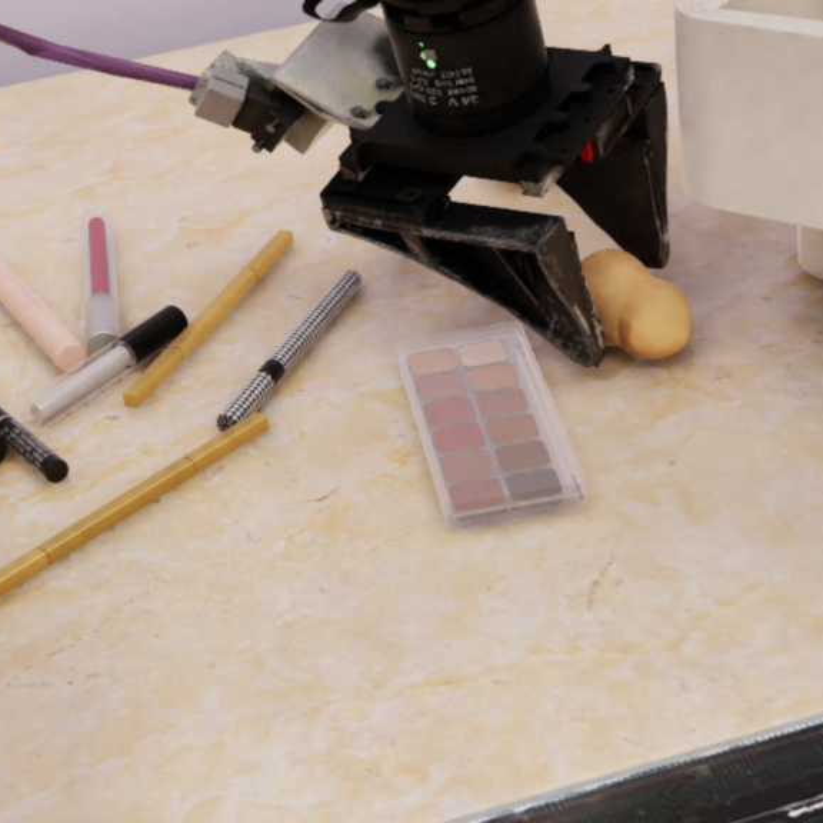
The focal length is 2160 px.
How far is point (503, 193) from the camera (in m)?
1.036
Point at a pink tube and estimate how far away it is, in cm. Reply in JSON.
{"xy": [37, 312], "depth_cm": 95.0}
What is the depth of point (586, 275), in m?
0.874
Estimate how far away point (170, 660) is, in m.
0.739
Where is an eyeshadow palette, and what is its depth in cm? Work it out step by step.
Position in the image: (456, 405)
Opposite edges: (422, 446), (555, 405)
Size in the image = √((555 - 422)² + (446 - 405)²) = 139 px
Physical size ≈ 5.5 cm
Distance = focal length × physical size / size in the image = 2160 × 5.5 / 139 = 85.5 cm
